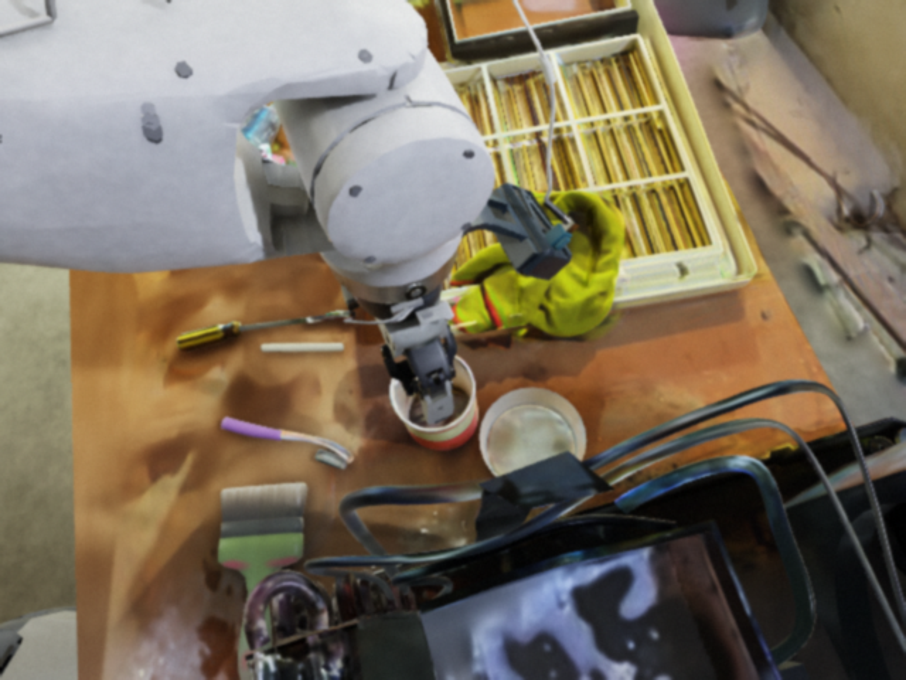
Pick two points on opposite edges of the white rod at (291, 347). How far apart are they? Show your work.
True size ≈ 9.0 cm
Edge pixels: (260, 348), (343, 346)
Size in the image = √((343 - 260)² + (348 - 346)²) = 83 px
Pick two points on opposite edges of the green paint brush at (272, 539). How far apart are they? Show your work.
True size ≈ 7.7 cm
Edge pixels: (221, 536), (302, 541)
Size in the image = √((302 - 221)² + (541 - 536)²) = 81 px
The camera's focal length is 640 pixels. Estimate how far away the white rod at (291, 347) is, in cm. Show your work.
Depth = focal length × true size / size in the image = 640 × 9.0 / 83 = 69.4 cm
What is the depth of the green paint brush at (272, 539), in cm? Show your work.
Depth = focal length × true size / size in the image = 640 × 7.7 / 81 = 60.8 cm
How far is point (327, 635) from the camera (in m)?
0.258
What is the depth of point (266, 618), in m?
0.568
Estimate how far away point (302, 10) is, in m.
0.230
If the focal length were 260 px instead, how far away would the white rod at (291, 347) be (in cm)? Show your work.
Depth = focal length × true size / size in the image = 260 × 9.0 / 83 = 28.2 cm
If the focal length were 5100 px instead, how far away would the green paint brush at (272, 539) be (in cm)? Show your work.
Depth = focal length × true size / size in the image = 5100 × 7.7 / 81 = 484.8 cm
